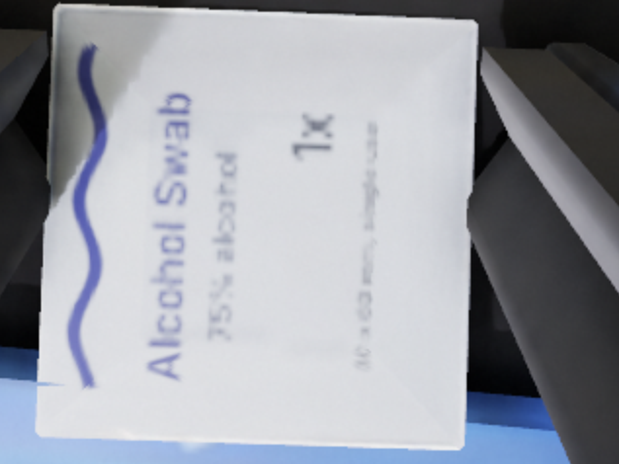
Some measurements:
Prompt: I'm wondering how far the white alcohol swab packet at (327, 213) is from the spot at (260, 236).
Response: Straight-line distance, the spot at (260, 236) to the white alcohol swab packet at (327, 213): 0.8 centimetres.

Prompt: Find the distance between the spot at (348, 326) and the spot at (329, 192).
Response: A string stretched from the spot at (348, 326) to the spot at (329, 192) would measure 1.6 centimetres.

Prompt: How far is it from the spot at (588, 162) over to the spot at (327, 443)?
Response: The 3D distance between the spot at (588, 162) and the spot at (327, 443) comes to 5.4 centimetres.

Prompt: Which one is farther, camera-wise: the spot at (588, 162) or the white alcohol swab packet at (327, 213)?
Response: Looking at the spot at (588, 162) and the white alcohol swab packet at (327, 213), the one further back is the white alcohol swab packet at (327, 213).

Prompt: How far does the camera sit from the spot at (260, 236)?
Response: The camera depth at the spot at (260, 236) is 10.6 centimetres.

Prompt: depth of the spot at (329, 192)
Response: The estimated depth of the spot at (329, 192) from the camera is 10.6 centimetres.

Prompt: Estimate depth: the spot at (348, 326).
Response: The spot at (348, 326) is at a depth of 10.7 centimetres.

